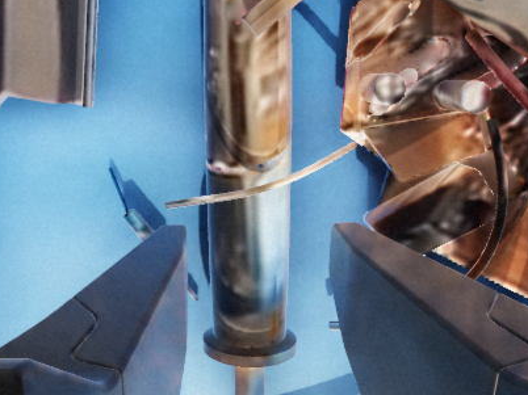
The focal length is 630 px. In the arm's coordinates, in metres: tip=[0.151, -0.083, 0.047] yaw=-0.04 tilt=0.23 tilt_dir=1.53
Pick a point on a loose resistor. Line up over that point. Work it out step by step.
Loose resistor: pixel (143, 226)
Spot straight below the gripper: (252, 235)
Offset right in the image ~ -0.022 m
Offset up in the image ~ -0.001 m
Image right, in the arm's axes = (cos(yaw), sin(yaw)) = (cos(-0.04), sin(-0.04)) = (0.999, -0.040)
Image up, in the arm's axes = (-sin(yaw), cos(yaw)) = (0.040, 0.999)
Move = offset right * image right + offset up * image up = -0.022 * (0.999, -0.040) + (-0.001) * (0.040, 0.999) = (-0.022, 0.000) m
Goal = tip + move = (0.151, -0.083) + (-0.022, 0.000) = (0.129, -0.083) m
Distance to move = sqrt((-0.022)**2 + 0.000**2) = 0.022 m
Lined up already (within 0.02 m)? 0.022 >= 0.02, so no
